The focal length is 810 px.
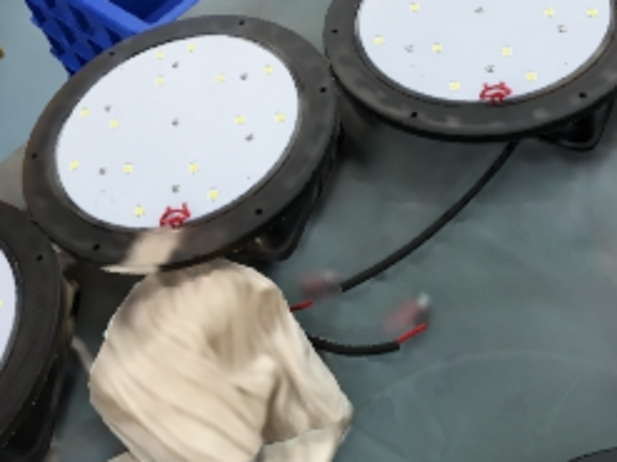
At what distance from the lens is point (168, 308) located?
431 mm

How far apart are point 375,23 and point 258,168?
0.429 feet

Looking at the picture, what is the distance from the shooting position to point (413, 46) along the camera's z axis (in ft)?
1.61

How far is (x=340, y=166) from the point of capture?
1.672 ft

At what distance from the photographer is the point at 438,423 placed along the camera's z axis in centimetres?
40.9

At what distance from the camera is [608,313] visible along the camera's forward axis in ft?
1.38

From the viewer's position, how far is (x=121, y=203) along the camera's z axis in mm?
468

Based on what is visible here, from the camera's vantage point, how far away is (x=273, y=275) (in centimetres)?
47.5

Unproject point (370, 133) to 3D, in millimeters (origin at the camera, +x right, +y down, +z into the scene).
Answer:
(40, -65, 519)

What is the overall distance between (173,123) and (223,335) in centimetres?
14.6

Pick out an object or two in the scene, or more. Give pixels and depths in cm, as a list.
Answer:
- cream rag (208, 383): 41.1 cm

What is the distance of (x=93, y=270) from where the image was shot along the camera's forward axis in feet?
1.65

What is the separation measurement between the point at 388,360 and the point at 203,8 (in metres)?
0.34

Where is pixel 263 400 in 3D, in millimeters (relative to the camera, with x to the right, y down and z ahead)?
(-22, 80, 411)
